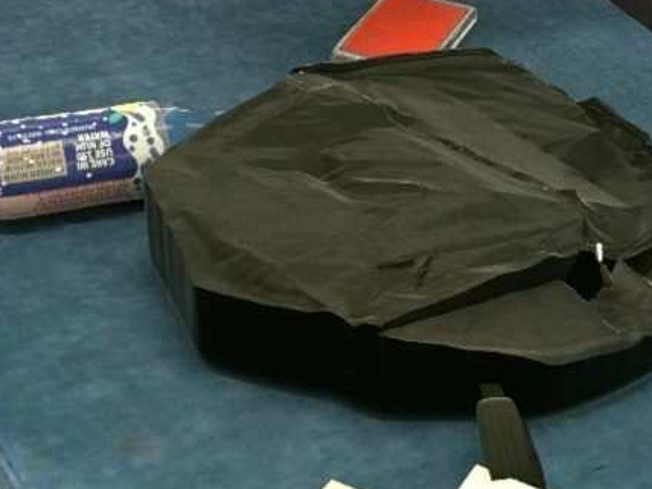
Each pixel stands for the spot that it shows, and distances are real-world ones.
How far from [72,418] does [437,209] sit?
0.279 meters

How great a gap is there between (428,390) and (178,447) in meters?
0.159

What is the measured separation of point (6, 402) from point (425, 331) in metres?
0.268

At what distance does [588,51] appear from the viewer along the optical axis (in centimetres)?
165.5

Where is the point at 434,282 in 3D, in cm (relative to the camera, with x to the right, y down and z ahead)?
(6.9, 2.4, 124.4)

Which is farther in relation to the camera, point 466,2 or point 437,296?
point 466,2

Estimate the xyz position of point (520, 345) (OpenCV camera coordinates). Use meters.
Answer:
(0.120, 0.062, 1.214)

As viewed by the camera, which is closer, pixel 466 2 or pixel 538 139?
pixel 538 139

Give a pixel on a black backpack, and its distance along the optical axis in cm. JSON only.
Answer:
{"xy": [619, 239], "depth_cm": 132.0}

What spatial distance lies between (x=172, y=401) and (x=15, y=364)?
4.24 inches

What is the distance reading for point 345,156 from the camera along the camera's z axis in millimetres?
1369

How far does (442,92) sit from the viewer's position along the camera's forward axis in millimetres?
1474

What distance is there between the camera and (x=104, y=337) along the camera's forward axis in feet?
4.262

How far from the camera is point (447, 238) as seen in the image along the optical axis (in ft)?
4.206

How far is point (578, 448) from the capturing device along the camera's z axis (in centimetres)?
122.7

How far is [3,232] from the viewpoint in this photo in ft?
4.574

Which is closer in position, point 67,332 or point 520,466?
point 520,466

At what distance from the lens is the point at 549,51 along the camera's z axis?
165.2cm
